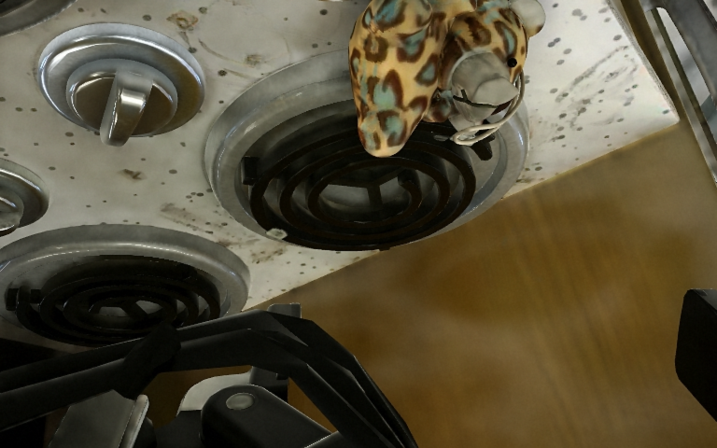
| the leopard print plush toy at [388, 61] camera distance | 8.1 in |
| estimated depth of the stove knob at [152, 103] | 9.2 in |
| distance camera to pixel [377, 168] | 11.4 in |
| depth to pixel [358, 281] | 15.0 in |
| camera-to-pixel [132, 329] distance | 15.4 in |
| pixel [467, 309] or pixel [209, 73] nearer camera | pixel [209, 73] |
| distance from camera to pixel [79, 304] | 14.4 in |
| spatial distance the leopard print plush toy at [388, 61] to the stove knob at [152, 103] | 3.2 in |
